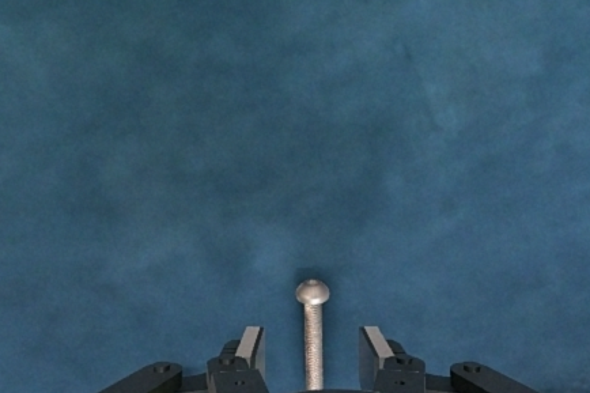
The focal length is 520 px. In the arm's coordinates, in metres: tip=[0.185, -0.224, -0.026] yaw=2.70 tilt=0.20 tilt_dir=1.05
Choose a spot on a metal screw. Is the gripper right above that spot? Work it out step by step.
Metal screw: pixel (311, 297)
Where the gripper would land: (311, 312)
Offset right in the image ≈ 0.000 m
Offset up in the image ≈ 0.009 m
Image right, in the arm's axes = (cos(yaw), sin(yaw)) = (cos(2.70), sin(2.70)) = (-0.904, 0.427)
Image up, in the arm's axes = (-sin(yaw), cos(yaw)) = (-0.427, -0.904)
Move = offset right × image right + offset up × image up = 0.000 × (-0.904, 0.427) + 0.009 × (-0.427, -0.904) = (-0.004, -0.008) m
Target = tip + move = (0.185, -0.224) + (-0.004, -0.008) = (0.181, -0.232) m
Length of the move = √((-0.004)² + (-0.008)²) = 0.009 m
Lined up (within 0.02 m)? 0.009 < 0.02, so yes
